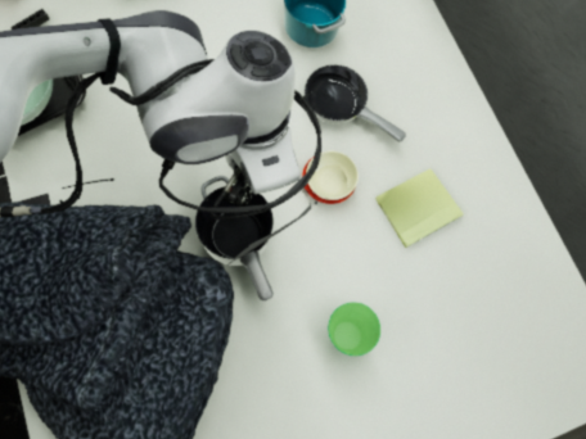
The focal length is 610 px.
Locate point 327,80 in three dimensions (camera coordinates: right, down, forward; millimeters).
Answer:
(63, -258, 1119)

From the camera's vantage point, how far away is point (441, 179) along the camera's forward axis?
1075 millimetres

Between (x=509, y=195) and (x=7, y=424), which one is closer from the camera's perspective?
(x=509, y=195)

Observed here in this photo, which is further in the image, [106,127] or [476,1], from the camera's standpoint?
[476,1]

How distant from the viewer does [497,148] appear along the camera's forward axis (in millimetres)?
1100

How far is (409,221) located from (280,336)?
28.9 cm

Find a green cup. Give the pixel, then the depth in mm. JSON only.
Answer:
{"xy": [345, 324], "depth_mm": 985}

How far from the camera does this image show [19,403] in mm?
1582

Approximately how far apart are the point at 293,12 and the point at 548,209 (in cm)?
98.2

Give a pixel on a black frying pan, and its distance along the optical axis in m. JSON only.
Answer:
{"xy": [337, 103], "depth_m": 1.107}

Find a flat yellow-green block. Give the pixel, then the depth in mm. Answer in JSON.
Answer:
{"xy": [428, 209], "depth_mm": 1045}

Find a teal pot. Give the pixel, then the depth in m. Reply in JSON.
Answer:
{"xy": [321, 22], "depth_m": 1.160}

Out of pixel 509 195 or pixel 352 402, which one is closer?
pixel 352 402

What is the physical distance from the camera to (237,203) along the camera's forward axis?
855 mm

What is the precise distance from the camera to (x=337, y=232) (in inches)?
40.70

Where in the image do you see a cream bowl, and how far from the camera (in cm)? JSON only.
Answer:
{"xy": [336, 176], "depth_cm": 105.9}

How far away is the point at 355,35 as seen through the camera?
115.9 centimetres

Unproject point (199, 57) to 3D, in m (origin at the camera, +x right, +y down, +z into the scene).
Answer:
(-0.105, -0.183, 0.684)

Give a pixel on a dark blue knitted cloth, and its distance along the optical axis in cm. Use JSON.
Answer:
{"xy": [122, 415], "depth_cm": 83.5}

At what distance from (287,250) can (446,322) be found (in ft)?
0.933

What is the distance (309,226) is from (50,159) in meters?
0.453

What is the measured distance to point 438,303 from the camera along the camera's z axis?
1006 millimetres

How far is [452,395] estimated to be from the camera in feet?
3.157
